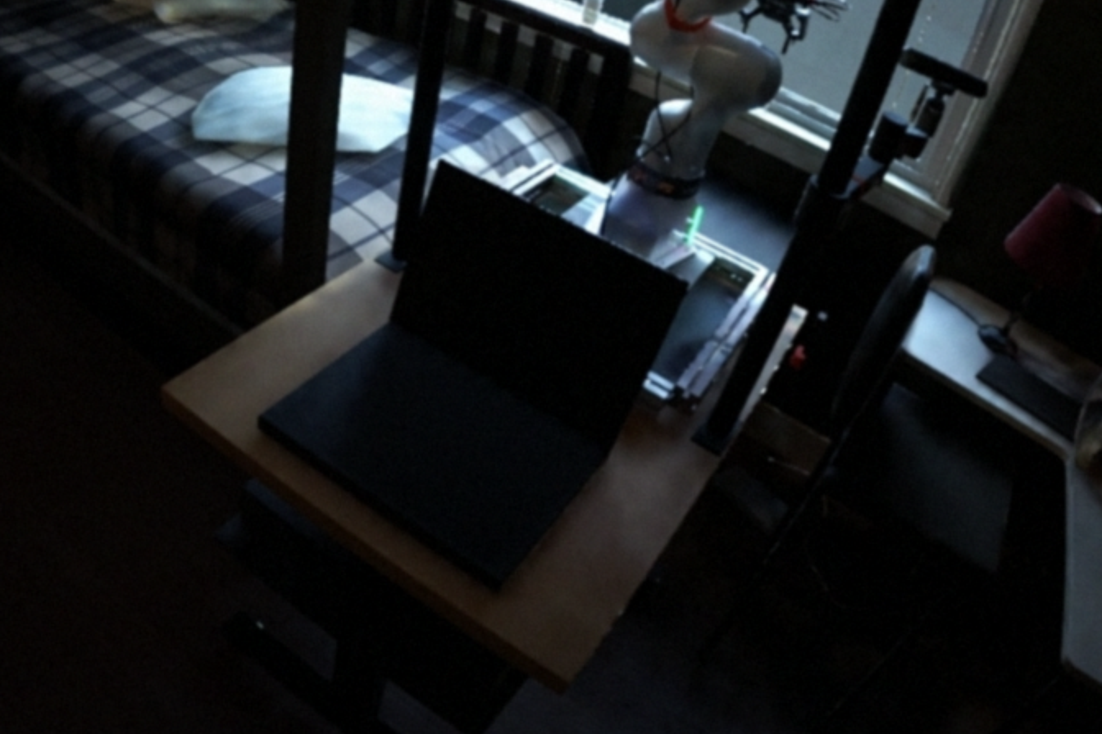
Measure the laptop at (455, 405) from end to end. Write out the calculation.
Real size ≈ 41.6 cm
Endpoints: (379, 514), (581, 226)
Size in the image = √((581 − 379)² + (514 − 226)²) = 352 px
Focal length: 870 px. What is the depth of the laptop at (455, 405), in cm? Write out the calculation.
Depth = focal length × real size ÷ size in the image = 870 × 41.6 ÷ 352 = 102.8 cm
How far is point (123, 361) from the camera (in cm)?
220.7
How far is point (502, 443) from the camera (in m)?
1.059
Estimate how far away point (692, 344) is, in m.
1.311
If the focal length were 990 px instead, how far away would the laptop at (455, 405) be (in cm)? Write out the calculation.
Depth = focal length × real size ÷ size in the image = 990 × 41.6 ÷ 352 = 117.0 cm
